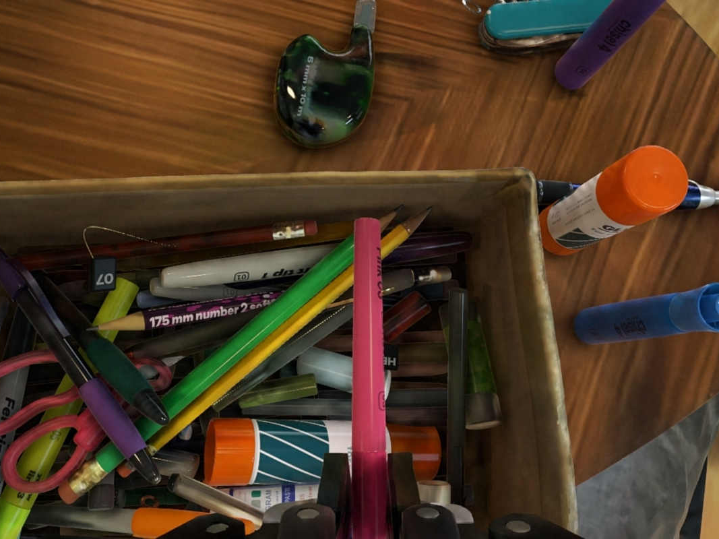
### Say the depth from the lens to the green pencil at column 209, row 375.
Approximately 293 mm

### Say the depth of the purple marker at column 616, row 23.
Approximately 326 mm

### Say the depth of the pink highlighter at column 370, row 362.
Approximately 206 mm

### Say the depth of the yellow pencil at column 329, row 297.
Approximately 298 mm

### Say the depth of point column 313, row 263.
Approximately 310 mm

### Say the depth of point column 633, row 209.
Approximately 284 mm

